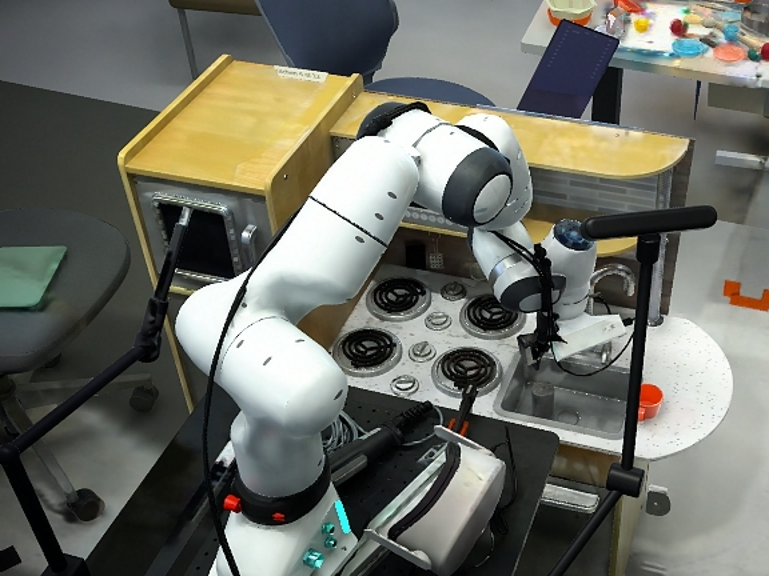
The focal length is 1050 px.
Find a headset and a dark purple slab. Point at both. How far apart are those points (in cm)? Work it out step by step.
Headset: at (475, 490), depth ≈ 141.5 cm
Dark purple slab: at (565, 87), depth ≈ 220.3 cm
Gap in the image plane ≈ 71.0 cm
Depth gap = 220.3 − 141.5 = 78.8 cm
Distance = √(gap in the image plane² + depth gap²) = √(71.0² + 78.8²) = 106.1 cm
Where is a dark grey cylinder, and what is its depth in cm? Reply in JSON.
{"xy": [542, 406], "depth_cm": 198.2}
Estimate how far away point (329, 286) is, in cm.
122.1
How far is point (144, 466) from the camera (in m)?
2.558
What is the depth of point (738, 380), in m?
2.777
